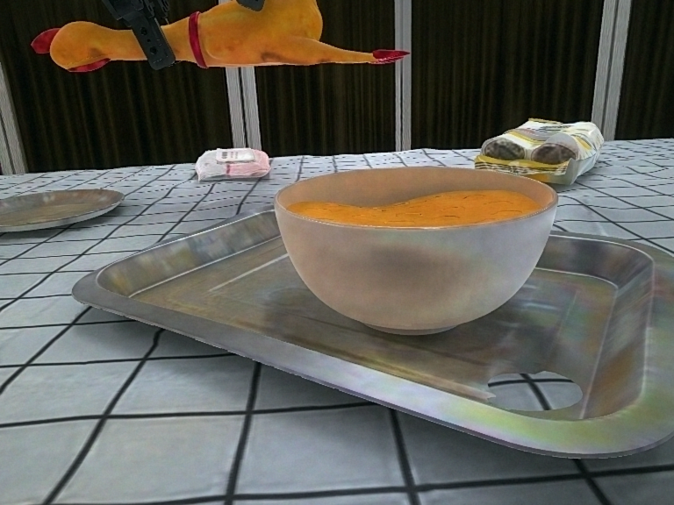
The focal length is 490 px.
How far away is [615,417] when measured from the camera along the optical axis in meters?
0.120

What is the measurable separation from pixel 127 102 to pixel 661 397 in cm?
101.5

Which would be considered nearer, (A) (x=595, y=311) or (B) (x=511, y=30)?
(A) (x=595, y=311)

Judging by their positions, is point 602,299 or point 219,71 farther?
point 219,71

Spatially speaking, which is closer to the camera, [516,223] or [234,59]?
[516,223]

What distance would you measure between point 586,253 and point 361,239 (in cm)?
15.4

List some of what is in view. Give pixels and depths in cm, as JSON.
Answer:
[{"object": "bowl", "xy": [362, 266], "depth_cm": 16.2}, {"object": "orange rubber chicken", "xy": [243, 32], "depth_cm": 41.2}]

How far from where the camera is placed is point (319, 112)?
108.9 cm

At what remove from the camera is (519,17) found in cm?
102.7

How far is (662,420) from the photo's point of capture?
0.392 ft

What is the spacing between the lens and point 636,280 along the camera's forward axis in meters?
0.217

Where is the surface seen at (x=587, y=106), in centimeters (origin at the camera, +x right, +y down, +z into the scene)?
(50.6, -29.5, 98.7)

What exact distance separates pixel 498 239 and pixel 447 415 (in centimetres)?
6.0

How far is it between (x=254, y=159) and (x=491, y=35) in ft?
2.446

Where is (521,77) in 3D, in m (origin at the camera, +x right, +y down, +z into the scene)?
(0.401, -0.380, 1.061)

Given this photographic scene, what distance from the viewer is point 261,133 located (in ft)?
3.253

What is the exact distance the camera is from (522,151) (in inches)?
19.38

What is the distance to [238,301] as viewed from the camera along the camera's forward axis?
0.777 ft
